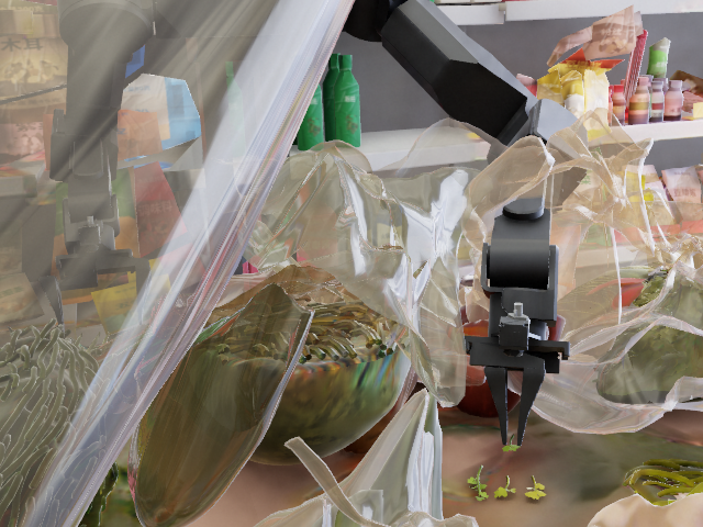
Pixel (323,391): less than 38 inches from camera? yep
Pixel (307,120): less than 60 inches from camera? nope
Pixel (490,339): less than 13 inches from camera? nope
Pixel (404,367): less than 49 inches from camera? yep
Pixel (289,436): less than 33 inches from camera? yep
Pixel (654,503): less than 12 inches from camera? nope
What is the distance between the camera and pixel (391,379)? Use inches. ~26.2 inches
